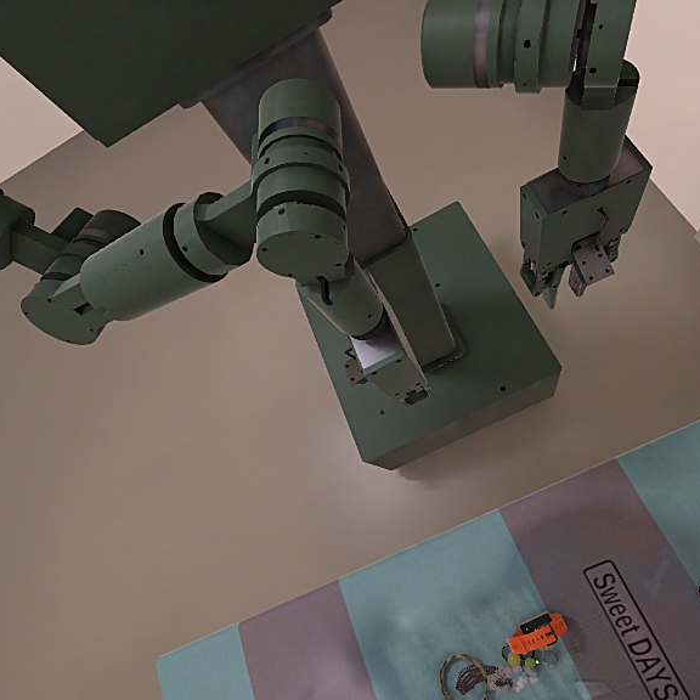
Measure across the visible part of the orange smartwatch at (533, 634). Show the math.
Physical span ≈ 7.3 cm
Edges: (509, 646), (563, 621)
Apparent span = √((563 − 509)² + (646 − 621)²) = 60 px
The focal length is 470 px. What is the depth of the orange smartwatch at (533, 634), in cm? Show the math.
Distance from the camera = focal length × physical span / apparent span = 470 × 7.3 / 60 = 57.2 cm
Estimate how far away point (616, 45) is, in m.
0.251
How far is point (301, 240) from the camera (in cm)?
26.7
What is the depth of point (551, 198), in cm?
38.7
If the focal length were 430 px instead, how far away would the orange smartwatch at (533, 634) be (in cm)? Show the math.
Distance from the camera = focal length × physical span / apparent span = 430 × 7.3 / 60 = 52.3 cm
